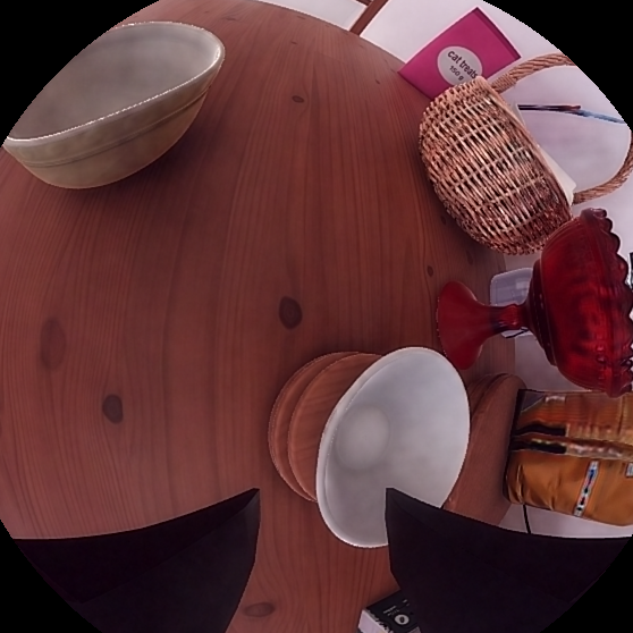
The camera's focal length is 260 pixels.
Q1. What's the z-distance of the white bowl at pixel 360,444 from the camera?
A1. 4.5 inches.

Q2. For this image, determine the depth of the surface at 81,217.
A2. 3.4 inches.

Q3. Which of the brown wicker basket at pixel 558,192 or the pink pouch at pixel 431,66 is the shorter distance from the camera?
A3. The brown wicker basket.

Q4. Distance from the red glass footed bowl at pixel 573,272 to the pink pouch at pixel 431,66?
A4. 16.5 inches.

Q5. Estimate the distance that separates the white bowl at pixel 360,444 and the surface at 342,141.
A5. 8.5 inches.

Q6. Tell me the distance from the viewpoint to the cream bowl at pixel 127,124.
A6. 2.1 inches.

